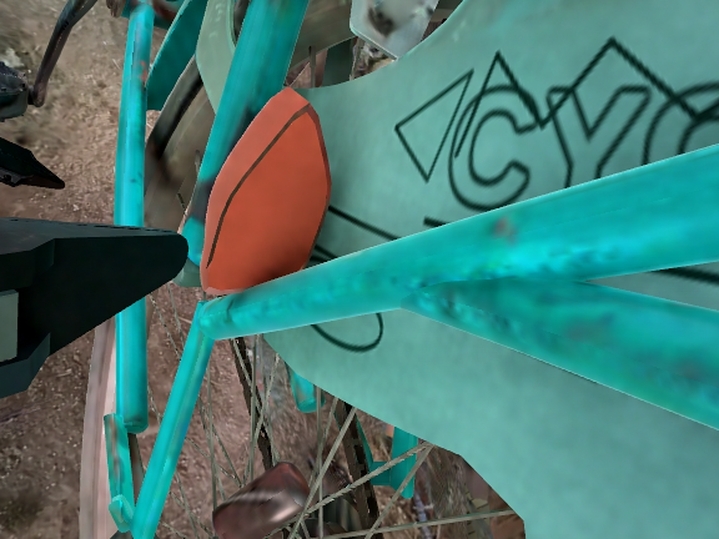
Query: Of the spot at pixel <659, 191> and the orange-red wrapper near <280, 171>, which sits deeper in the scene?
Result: orange-red wrapper near <280, 171>
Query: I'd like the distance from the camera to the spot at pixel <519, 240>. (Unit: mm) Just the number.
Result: 107
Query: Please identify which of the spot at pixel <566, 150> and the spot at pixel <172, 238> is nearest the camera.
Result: spot at pixel <172, 238>
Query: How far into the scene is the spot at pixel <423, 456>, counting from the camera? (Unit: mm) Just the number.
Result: 235
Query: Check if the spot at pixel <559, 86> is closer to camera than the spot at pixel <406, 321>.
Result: Yes.
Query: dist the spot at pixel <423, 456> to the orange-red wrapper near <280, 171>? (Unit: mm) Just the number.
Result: 125
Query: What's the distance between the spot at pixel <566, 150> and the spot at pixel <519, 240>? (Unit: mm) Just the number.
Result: 47
